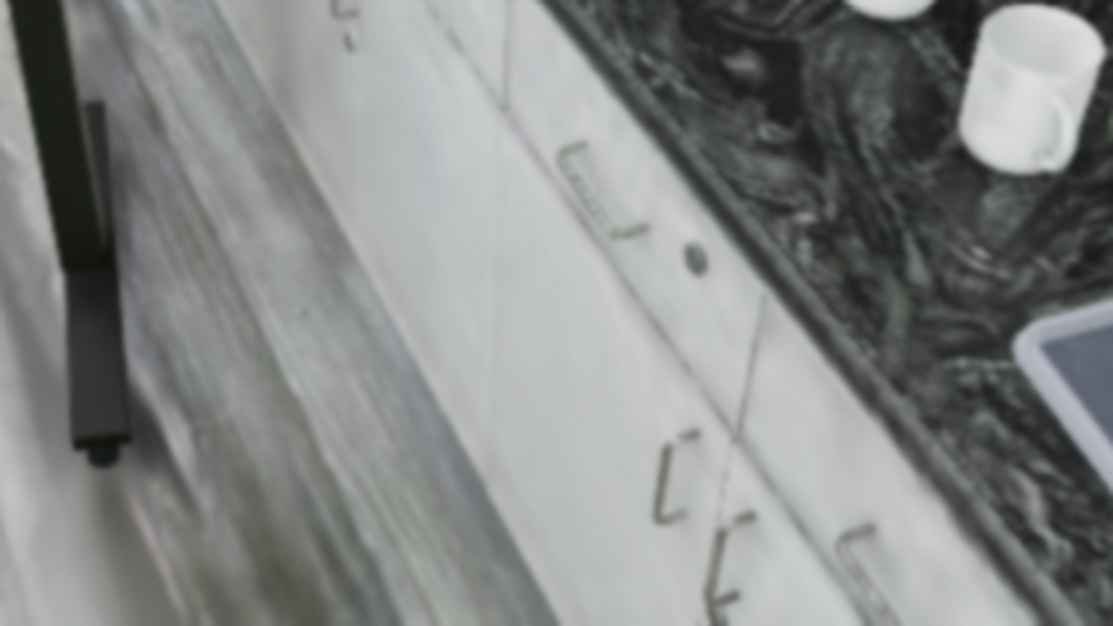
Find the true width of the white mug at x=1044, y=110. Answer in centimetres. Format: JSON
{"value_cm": 8}
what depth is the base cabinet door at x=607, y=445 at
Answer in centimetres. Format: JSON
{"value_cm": 151}
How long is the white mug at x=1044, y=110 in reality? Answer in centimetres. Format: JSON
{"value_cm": 11}
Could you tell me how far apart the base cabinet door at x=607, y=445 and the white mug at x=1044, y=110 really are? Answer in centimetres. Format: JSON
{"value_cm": 55}
